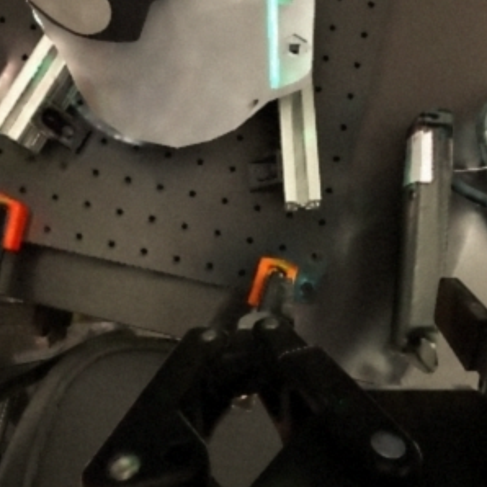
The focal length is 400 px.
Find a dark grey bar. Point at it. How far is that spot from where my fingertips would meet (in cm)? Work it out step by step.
Where the fingertips would meet: pixel (363, 292), depth ≈ 17.2 cm
Dark grey bar: pixel (427, 159), depth ≈ 27.9 cm
Ahead = object depth − fingertip depth = 27.9 − 17.2 = 10.7 cm
Right of the fingertips ≈ 6.6 cm
Down from the fingertips ≈ -9.2 cm
Distance = √(ahead² + right² + down²) = √(10.7² + 6.6² + (-9.2)²) = 15.6 cm
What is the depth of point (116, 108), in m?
0.240
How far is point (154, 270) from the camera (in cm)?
31.0
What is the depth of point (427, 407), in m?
0.093
